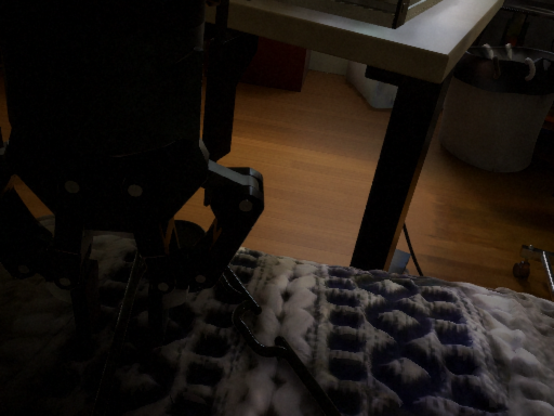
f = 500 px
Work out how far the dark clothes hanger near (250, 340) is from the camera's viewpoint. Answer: 27.1 cm
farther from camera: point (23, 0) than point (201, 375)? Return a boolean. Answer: false
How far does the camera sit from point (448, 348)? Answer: 29.5 cm
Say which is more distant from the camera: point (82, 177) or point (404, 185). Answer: point (404, 185)
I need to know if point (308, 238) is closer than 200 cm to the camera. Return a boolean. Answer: true
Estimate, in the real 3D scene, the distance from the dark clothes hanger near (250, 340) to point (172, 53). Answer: 16.2 cm
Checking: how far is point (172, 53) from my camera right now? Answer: 17.0 cm
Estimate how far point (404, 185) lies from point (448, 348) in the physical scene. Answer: 50.1 cm
